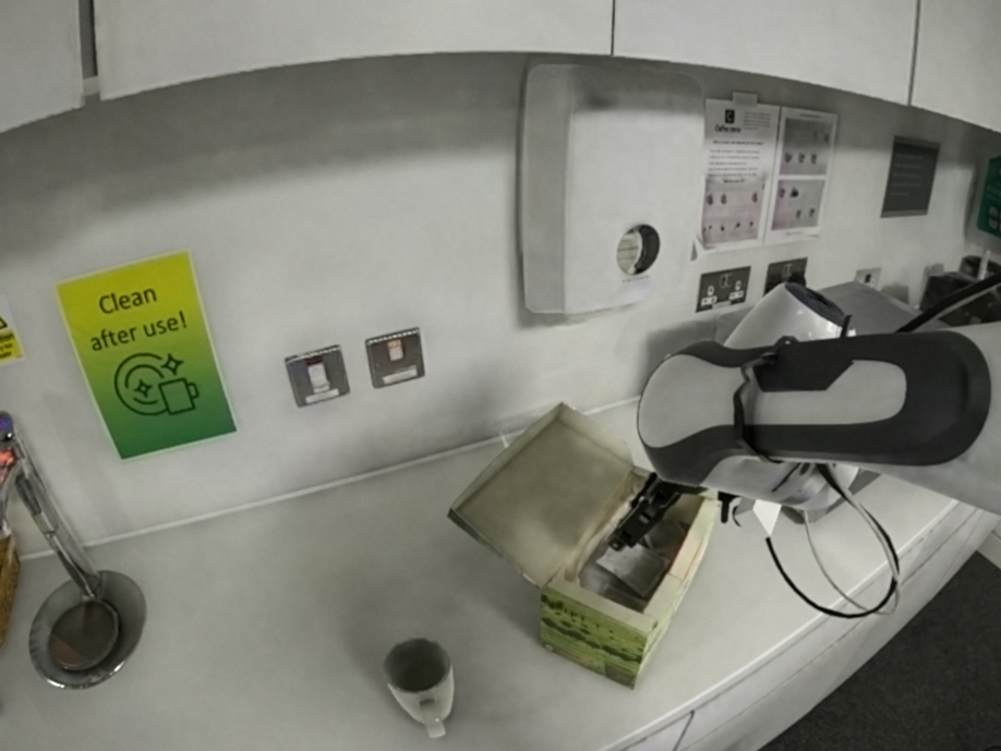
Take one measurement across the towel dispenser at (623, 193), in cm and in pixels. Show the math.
True size ≈ 26.6 cm
Edge pixels: (522, 189), (698, 197)
Size in pixels = √((698 - 522)² + (197 - 189)²) = 176 px
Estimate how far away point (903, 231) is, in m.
1.400
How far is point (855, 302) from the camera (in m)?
0.962
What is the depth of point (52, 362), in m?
0.567
